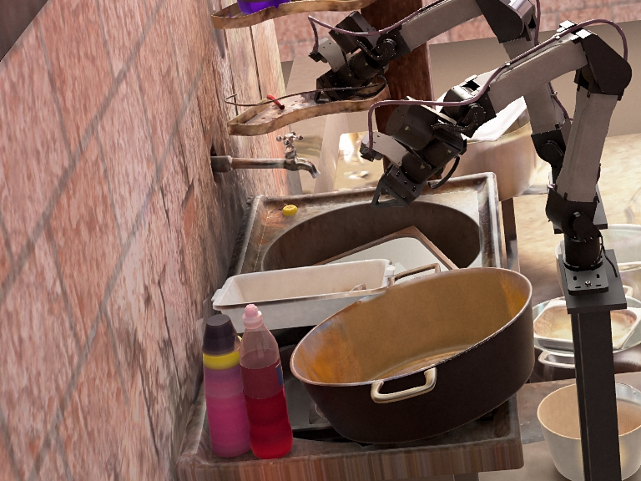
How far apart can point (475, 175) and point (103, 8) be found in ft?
3.92

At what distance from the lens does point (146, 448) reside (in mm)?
2100

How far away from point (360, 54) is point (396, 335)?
68.7cm

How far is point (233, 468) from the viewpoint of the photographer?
2252 mm

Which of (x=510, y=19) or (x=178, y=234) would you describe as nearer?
(x=178, y=234)

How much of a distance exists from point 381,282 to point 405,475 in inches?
22.49

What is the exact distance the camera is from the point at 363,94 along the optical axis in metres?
3.03

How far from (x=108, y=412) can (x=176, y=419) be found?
0.39 m

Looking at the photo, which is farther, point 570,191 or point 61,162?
point 570,191

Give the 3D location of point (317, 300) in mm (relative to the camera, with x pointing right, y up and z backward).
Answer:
(-5, -102, -2521)

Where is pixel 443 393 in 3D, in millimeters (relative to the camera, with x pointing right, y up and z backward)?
(181, -226, -2169)

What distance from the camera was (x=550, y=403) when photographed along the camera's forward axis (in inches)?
141.51

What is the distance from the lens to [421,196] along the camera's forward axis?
121.78 inches

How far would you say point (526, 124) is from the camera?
3917 mm

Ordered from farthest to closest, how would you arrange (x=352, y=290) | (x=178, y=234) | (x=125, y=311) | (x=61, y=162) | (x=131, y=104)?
(x=352, y=290) > (x=178, y=234) > (x=131, y=104) > (x=125, y=311) > (x=61, y=162)

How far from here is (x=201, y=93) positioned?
2.77 meters

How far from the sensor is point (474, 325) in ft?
8.17

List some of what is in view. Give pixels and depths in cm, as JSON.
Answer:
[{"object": "large round pot", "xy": [440, 382], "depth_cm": 215.9}, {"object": "red detergent bottle", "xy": [264, 352], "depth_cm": 221.0}]
